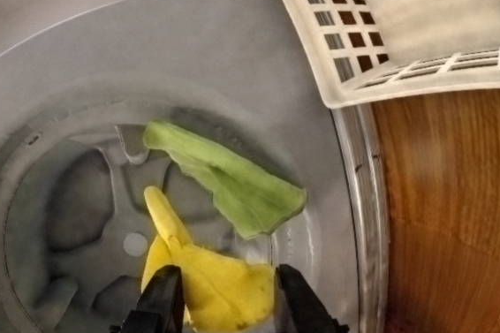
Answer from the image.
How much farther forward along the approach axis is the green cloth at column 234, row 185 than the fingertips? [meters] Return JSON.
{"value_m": 0.059}
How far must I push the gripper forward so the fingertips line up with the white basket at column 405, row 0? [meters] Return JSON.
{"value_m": 0.022}
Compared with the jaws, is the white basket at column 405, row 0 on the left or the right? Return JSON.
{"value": "right"}
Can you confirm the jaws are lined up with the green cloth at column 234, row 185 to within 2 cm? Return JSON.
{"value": false}
